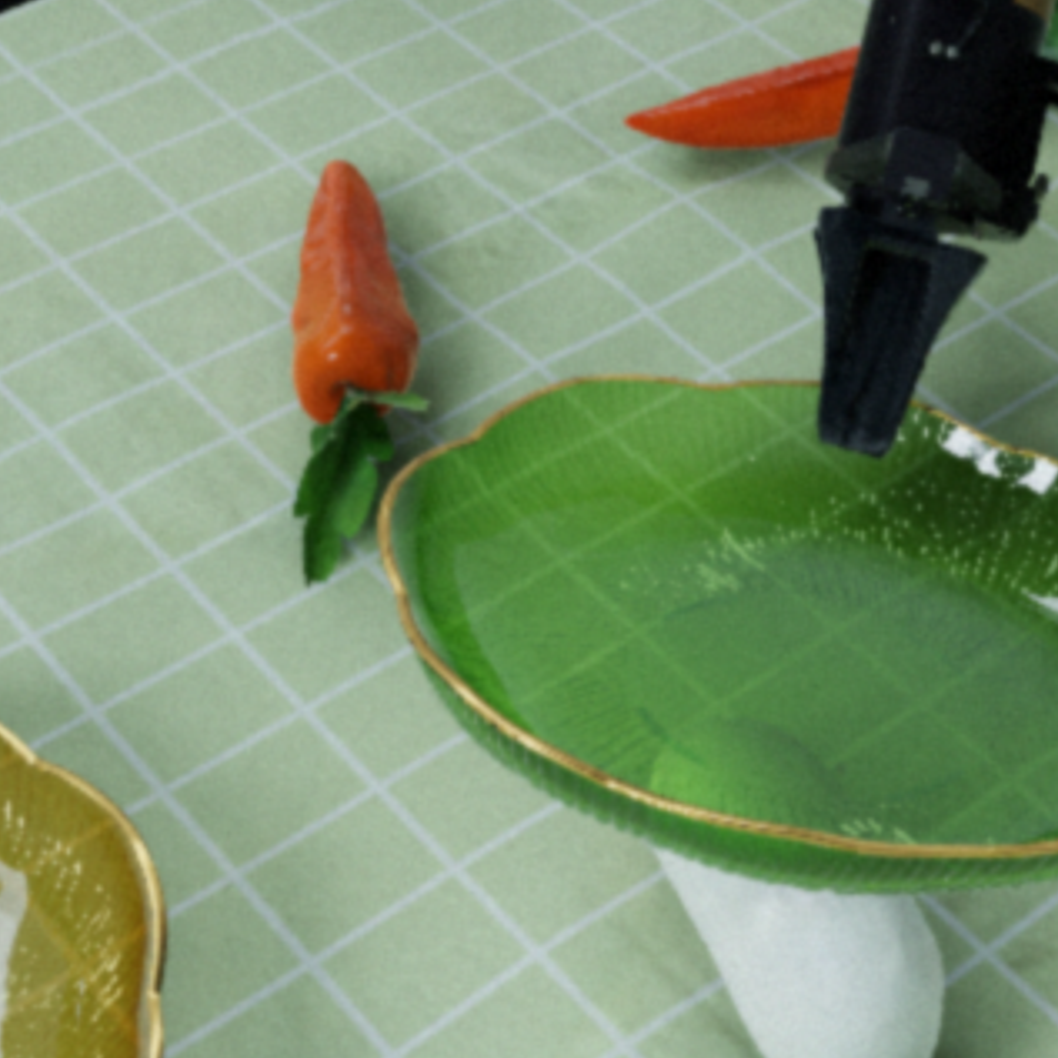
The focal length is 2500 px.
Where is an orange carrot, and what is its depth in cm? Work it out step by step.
Location: (348, 308)
Edges: (294, 374), (413, 372)
Apparent span = sqrt((413 - 294)^2 + (374 - 372)^2) = 119 px
Actual span ≈ 3.8 cm
Depth = focal length * actual span / apparent span = 2500 * 3.8 / 119 = 79.8 cm
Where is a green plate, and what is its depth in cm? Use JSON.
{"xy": [892, 695], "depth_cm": 70.9}
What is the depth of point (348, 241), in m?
0.86
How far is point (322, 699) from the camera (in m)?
0.75
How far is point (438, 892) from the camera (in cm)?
70.0
